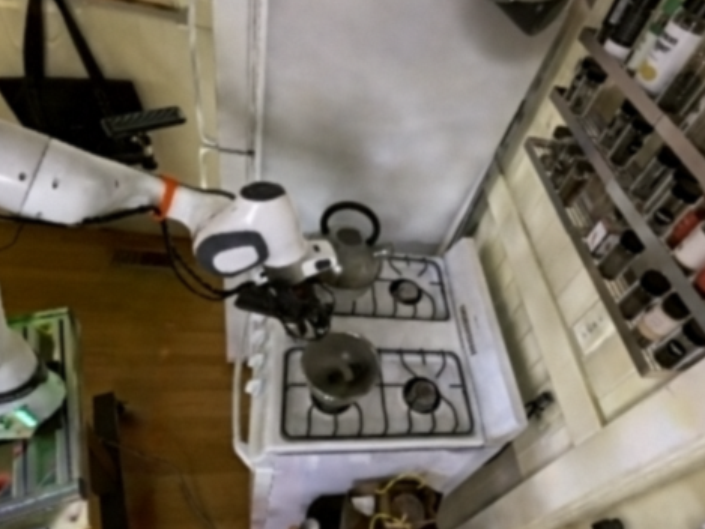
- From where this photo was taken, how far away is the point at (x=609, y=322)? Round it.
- 83 cm.
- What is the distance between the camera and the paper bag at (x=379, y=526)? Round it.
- 110 cm.
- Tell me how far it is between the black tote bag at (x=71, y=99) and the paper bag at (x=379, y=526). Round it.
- 189 cm.
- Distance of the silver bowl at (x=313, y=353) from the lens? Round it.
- 106 cm.
